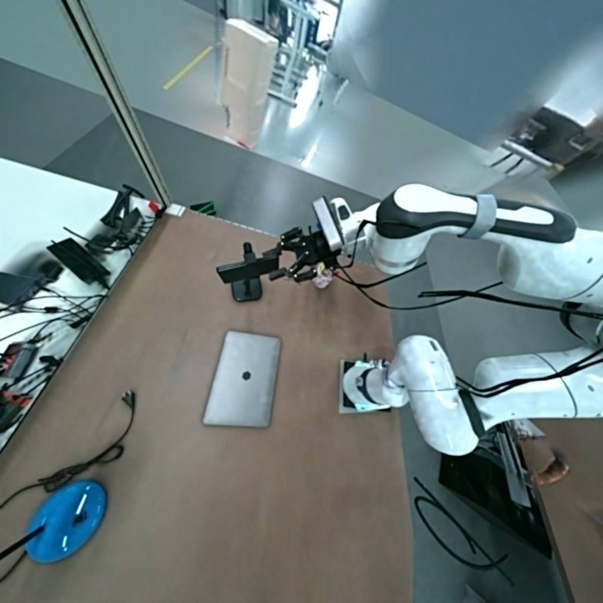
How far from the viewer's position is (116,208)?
29.61 inches

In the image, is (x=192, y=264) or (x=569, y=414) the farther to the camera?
(x=192, y=264)

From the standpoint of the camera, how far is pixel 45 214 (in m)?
0.695

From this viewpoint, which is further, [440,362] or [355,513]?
[355,513]

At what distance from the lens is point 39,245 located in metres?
0.649

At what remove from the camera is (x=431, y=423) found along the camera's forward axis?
0.383 metres

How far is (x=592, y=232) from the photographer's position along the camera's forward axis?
257 millimetres

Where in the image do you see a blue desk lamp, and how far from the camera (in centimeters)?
[47,530], 40.8 centimeters

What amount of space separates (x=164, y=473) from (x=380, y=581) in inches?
28.95

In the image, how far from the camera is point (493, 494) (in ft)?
3.654

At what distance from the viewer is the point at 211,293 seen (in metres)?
0.744

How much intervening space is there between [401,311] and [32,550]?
2.314m

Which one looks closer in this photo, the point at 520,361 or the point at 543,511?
the point at 520,361

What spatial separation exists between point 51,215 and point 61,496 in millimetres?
948

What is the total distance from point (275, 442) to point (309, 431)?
0.125 meters

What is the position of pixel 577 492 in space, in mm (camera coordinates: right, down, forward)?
(1320, 914, 847)

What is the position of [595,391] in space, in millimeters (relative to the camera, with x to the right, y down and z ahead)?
(472, 144, 285)

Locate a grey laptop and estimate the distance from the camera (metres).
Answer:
(238, 372), 0.645 metres

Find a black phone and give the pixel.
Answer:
[238, 274]

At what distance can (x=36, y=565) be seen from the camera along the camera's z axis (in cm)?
40.6
